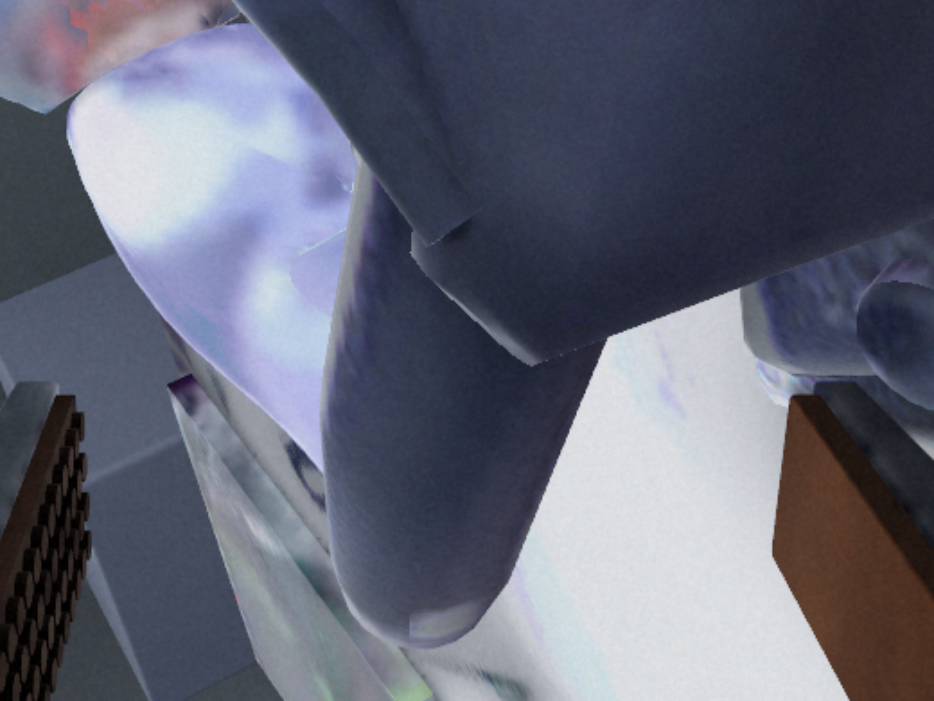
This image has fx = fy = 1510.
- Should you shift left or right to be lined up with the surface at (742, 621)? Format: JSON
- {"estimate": "right"}
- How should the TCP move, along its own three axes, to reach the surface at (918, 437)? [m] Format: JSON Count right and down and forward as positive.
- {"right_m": 0.088, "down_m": 0.036, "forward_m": 0.067}
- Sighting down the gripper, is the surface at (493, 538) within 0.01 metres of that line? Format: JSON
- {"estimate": false}
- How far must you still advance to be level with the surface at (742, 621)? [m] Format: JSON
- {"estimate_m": 0.232}
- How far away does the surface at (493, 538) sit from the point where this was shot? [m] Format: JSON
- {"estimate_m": 0.207}
